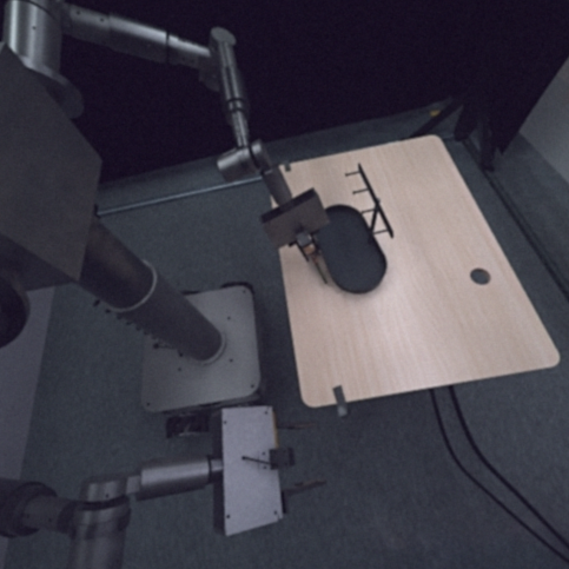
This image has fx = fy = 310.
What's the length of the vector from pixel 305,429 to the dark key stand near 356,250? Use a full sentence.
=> Pixel 305,429 and the dark key stand near 356,250 are 0.91 m apart.
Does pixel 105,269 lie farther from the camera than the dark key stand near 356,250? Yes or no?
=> no
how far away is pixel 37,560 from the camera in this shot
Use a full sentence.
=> The camera is separated from pixel 37,560 by 1.30 m.
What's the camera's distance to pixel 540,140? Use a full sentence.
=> As far as I can tell, pixel 540,140 is 1.85 m from the camera.
